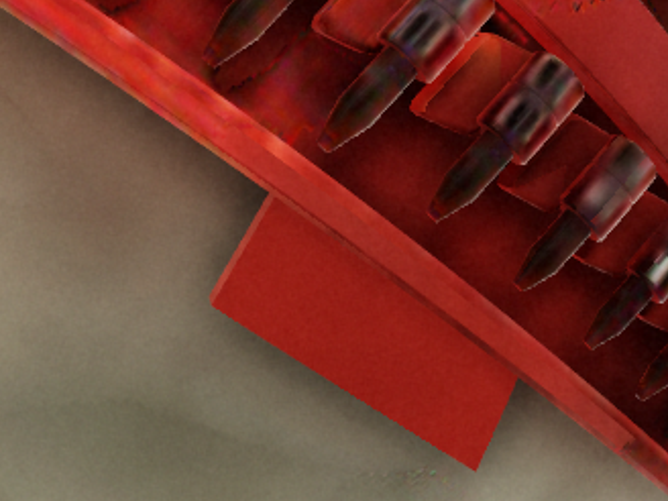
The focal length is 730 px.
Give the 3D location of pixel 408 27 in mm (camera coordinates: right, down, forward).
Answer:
(13, -35, 113)

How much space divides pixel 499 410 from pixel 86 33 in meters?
0.106

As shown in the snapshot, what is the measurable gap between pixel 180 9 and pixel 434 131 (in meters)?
0.051

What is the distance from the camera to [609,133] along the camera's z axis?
0.143 meters

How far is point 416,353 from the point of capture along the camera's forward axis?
0.135 m

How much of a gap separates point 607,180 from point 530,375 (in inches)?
1.60

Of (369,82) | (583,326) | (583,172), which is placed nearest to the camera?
(369,82)

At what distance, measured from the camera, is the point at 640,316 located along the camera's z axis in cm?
15.5

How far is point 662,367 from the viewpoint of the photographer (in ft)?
0.508

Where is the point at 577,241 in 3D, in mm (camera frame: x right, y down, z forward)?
(47, -2, 135)

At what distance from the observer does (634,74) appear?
0.432 feet

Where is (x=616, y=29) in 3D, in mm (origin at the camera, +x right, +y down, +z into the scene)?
(55, -40, 128)

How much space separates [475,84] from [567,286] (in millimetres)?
51

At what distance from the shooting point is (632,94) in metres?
0.133

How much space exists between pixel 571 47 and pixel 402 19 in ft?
0.115

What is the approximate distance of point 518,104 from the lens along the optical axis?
0.122 meters

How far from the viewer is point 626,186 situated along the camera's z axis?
0.132m

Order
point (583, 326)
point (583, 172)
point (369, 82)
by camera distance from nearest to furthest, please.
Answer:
1. point (369, 82)
2. point (583, 172)
3. point (583, 326)

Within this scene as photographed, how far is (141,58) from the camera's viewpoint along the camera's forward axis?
10.5 centimetres

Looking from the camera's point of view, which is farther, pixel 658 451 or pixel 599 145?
pixel 658 451

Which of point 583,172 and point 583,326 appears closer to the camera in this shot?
point 583,172

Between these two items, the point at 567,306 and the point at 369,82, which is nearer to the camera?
the point at 369,82

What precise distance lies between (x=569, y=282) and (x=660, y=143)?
0.035 m
